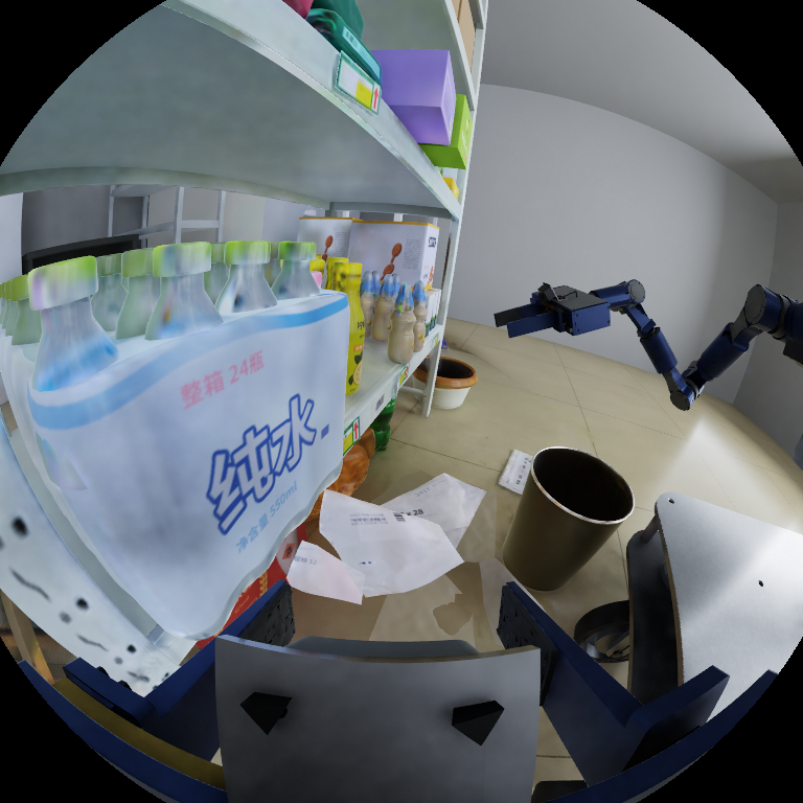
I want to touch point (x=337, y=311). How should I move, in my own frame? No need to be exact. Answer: Left by 5 centimeters, up by 17 centimeters, forward by 10 centimeters.
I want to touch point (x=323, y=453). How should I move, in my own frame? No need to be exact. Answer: Left by 7 centimeters, up by 6 centimeters, forward by 15 centimeters.
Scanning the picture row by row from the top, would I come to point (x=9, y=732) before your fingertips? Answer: No.
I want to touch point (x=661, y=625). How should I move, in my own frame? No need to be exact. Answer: Right by 33 centimeters, down by 18 centimeters, forward by 15 centimeters.
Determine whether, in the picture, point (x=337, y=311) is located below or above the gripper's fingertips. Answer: Above.
